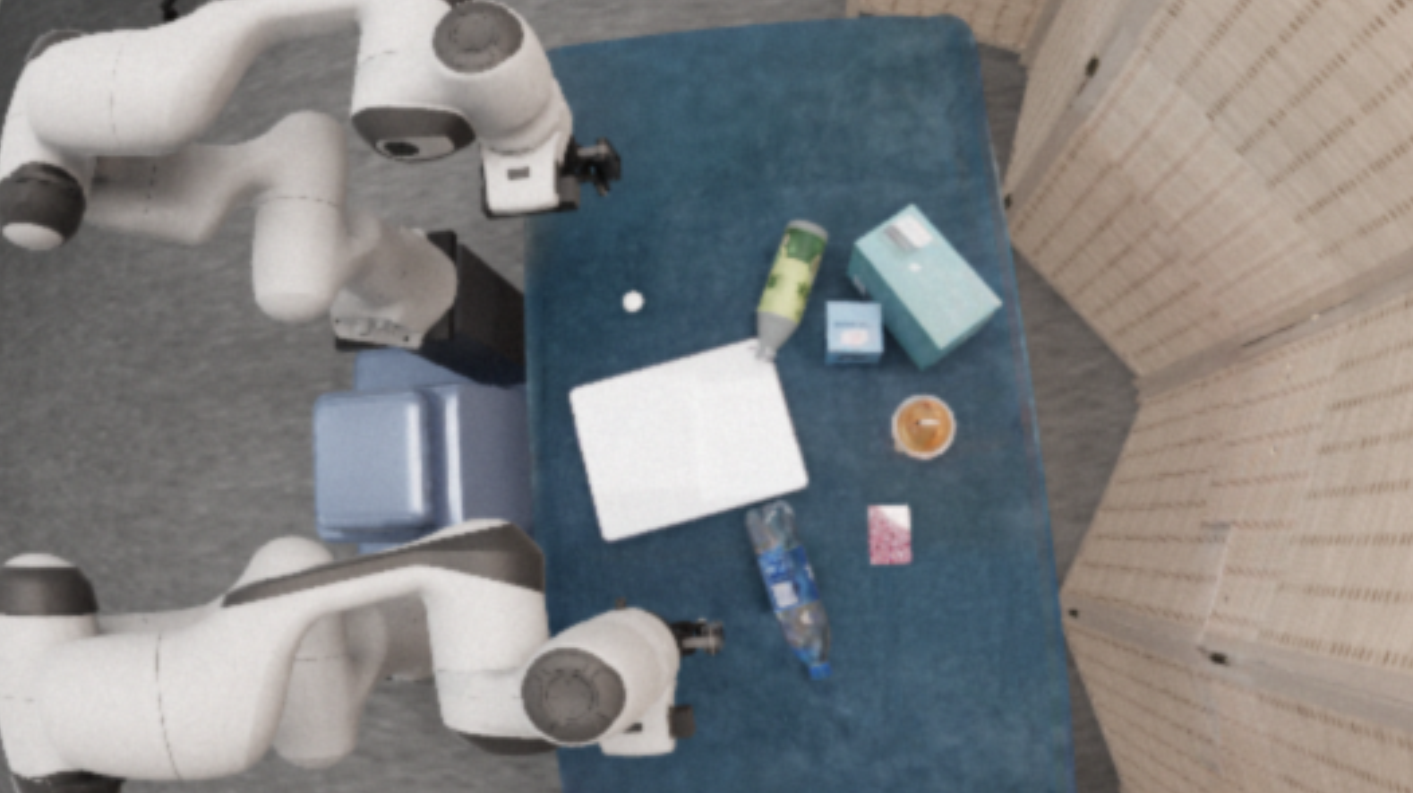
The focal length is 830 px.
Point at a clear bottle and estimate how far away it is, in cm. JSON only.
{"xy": [783, 573], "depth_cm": 104.2}
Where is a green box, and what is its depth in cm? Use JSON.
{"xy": [928, 275], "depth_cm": 102.7}
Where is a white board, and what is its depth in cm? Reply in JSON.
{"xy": [656, 436], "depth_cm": 113.6}
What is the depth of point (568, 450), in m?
1.135
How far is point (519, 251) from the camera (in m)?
1.968
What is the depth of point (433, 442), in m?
1.140
